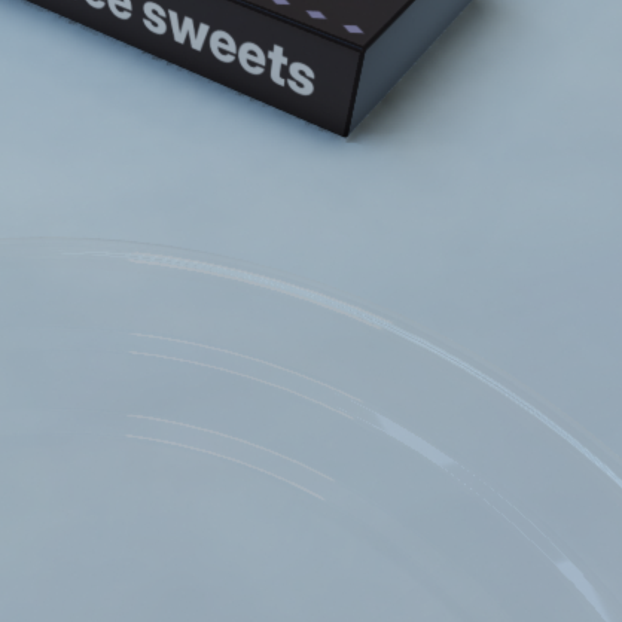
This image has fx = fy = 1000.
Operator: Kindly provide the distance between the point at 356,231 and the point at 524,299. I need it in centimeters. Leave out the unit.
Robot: 3.2
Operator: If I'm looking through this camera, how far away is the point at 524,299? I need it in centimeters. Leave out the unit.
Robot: 18.8
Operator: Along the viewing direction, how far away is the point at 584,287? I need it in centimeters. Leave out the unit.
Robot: 19.1
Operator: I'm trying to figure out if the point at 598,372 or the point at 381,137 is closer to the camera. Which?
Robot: point at 598,372
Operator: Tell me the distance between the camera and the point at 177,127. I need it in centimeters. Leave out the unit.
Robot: 20.9
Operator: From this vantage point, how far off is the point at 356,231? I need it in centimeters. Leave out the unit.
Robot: 19.4
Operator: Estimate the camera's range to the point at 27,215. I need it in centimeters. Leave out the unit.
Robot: 18.7
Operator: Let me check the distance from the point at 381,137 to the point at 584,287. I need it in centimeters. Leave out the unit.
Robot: 5.1
